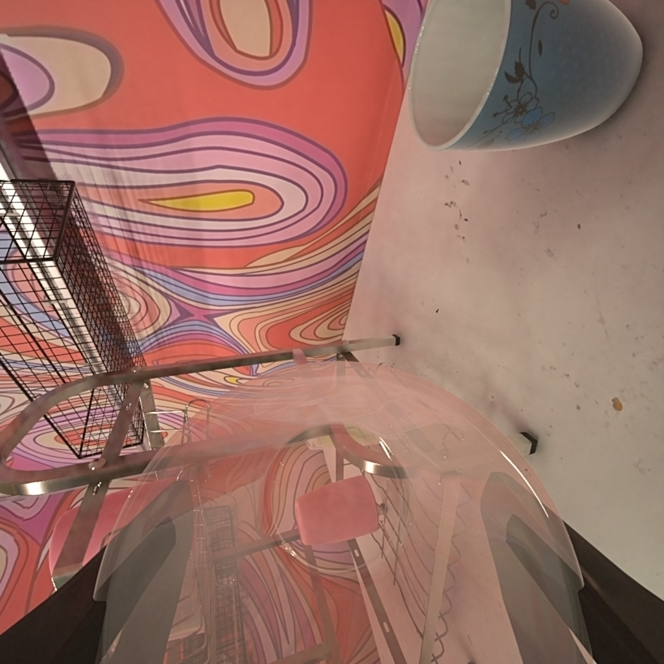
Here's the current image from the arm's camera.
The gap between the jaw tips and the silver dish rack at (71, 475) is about 23.4cm.
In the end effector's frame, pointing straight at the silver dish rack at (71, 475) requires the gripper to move down.
